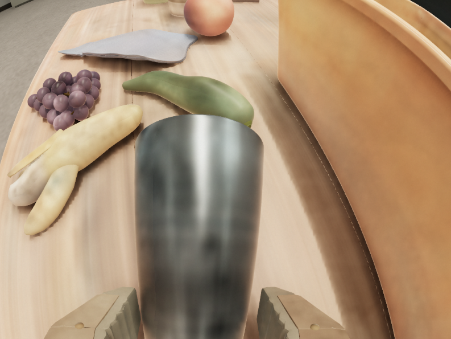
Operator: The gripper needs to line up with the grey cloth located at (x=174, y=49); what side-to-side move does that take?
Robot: left 3.2 centimeters
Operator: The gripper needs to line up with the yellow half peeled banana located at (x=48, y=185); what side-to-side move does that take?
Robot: left 10.9 centimeters
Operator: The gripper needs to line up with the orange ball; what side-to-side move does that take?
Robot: right 1.0 centimeters
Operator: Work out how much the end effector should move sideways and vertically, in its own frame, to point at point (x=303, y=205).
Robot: right 7.7 centimeters, then up 2.4 centimeters
